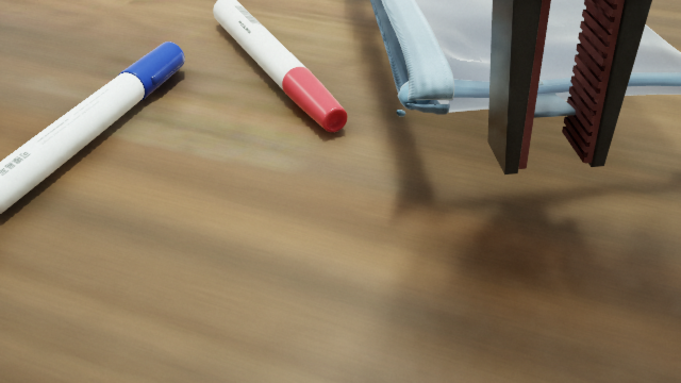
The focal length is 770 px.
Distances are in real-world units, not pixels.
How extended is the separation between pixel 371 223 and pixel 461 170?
0.173ft

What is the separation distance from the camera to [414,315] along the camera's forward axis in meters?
0.255

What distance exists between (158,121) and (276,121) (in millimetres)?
56

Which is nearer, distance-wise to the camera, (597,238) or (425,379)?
(425,379)

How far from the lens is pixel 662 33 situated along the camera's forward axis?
431 mm

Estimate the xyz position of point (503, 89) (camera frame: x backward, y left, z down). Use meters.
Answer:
(-0.251, -0.053, -0.033)

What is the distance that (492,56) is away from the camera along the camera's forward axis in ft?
0.852

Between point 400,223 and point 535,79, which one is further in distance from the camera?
point 400,223

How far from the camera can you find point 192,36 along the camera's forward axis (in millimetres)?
438

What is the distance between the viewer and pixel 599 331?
0.248 meters

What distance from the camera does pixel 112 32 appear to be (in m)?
0.445

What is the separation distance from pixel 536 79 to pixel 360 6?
244 millimetres

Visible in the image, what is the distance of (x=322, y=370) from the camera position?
237 millimetres

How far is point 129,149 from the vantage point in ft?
1.121

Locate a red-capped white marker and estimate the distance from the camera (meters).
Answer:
(250, 31), 0.406 meters

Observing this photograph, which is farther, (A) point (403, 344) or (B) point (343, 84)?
(B) point (343, 84)

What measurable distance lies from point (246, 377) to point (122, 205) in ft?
0.349

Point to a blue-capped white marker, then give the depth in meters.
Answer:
(128, 94), 0.359 meters

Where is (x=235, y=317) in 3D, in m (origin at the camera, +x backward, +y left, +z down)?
(-0.256, 0.035, 0.042)
